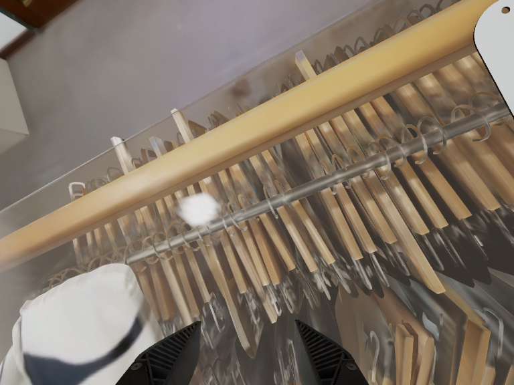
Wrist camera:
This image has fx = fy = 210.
the point at x=40, y=354 sideways correction (centimetres; positive means right): -20
the point at x=109, y=309 sideways correction (centimetres; count right as positive): -13
the point at x=41, y=345 sideways correction (centimetres; count right as positive): -20
